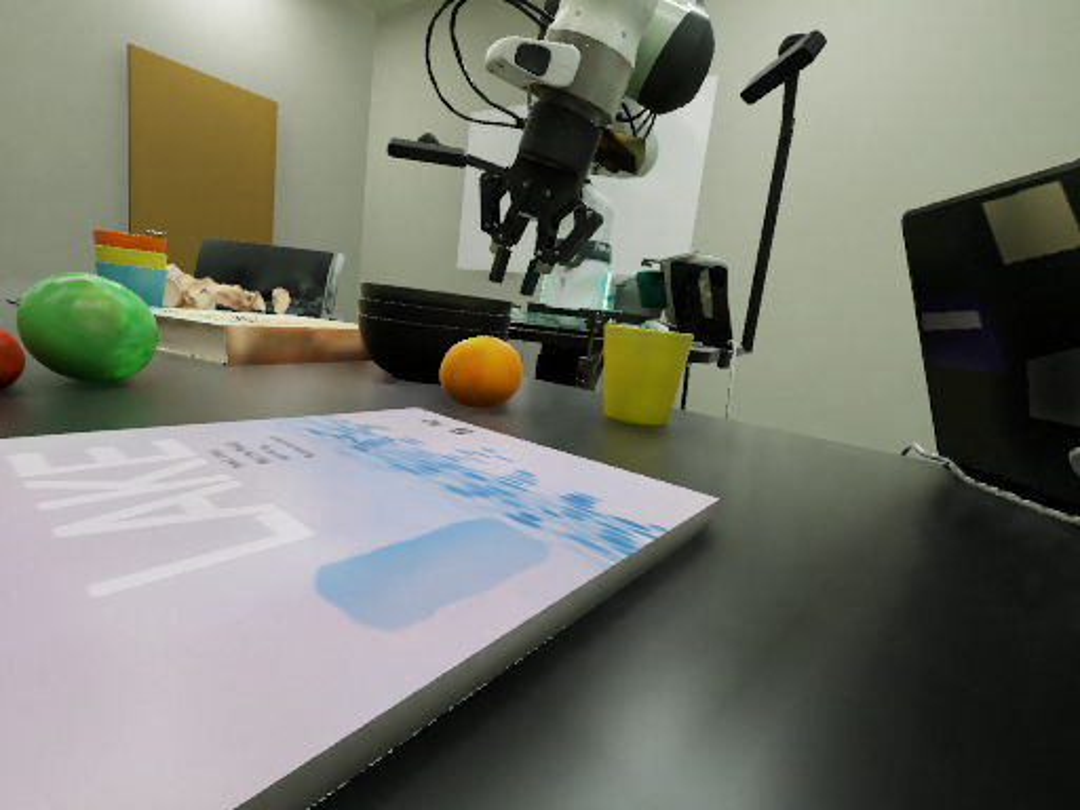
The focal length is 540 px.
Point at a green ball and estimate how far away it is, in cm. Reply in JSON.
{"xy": [53, 330], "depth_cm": 34.7}
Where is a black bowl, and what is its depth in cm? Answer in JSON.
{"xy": [463, 302], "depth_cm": 52.5}
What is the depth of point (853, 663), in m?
0.15
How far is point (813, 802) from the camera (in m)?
0.10
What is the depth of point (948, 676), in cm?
15.2
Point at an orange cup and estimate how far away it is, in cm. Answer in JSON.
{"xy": [125, 243], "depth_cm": 67.3}
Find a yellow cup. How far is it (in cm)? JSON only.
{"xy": [650, 395], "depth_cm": 44.8}
